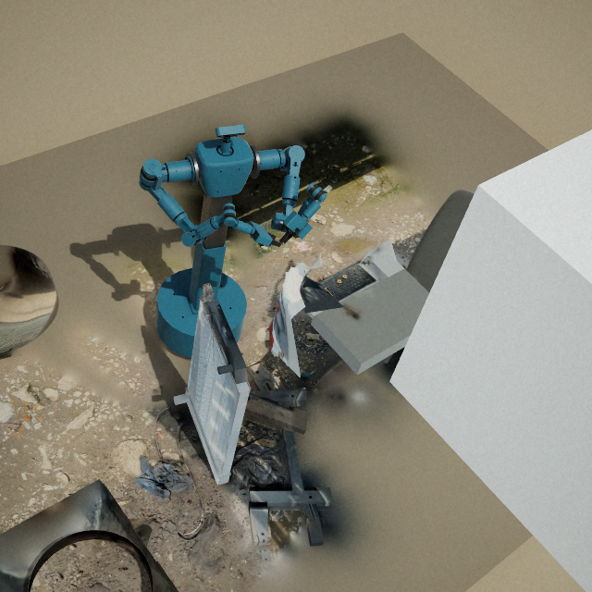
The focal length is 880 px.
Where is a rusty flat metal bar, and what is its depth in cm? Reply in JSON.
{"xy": [273, 409], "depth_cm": 523.5}
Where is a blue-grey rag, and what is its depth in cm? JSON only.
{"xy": [168, 476], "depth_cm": 491.9}
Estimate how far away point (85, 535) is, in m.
4.51
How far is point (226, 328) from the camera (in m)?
4.37
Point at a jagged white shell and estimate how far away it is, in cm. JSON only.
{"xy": [283, 323], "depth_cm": 446.2}
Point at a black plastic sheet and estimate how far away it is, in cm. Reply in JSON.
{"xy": [261, 462], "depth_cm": 508.6}
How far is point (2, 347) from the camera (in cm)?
515.6
